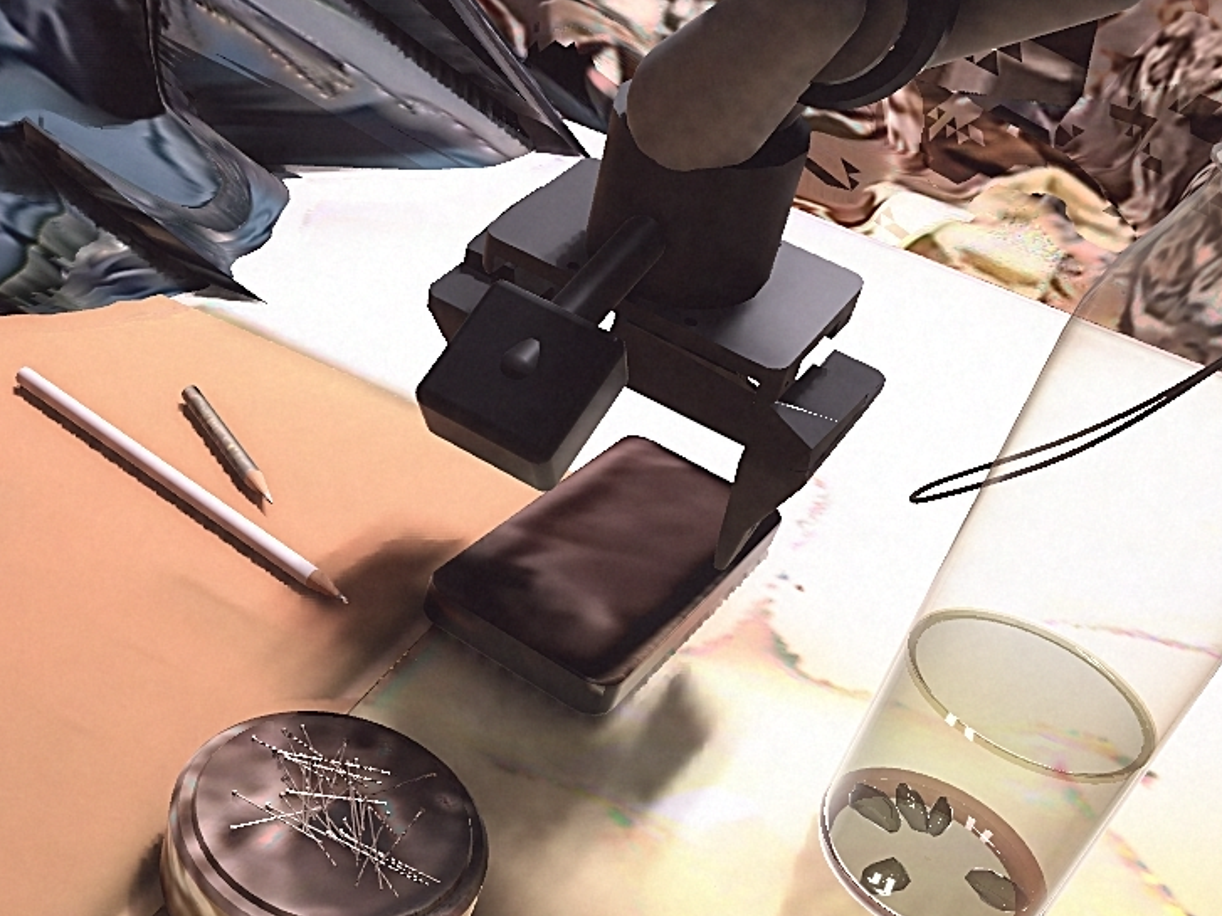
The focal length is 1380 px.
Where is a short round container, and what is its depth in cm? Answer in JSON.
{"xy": [331, 884], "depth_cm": 33.8}
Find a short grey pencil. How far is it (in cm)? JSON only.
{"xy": [241, 463], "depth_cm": 51.6}
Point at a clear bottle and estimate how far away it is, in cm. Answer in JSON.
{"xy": [1155, 573], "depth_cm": 32.5}
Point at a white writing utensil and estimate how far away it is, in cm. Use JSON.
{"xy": [289, 558], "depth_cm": 47.4}
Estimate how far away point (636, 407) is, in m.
0.650
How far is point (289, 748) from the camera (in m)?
0.371
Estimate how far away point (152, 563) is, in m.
0.467
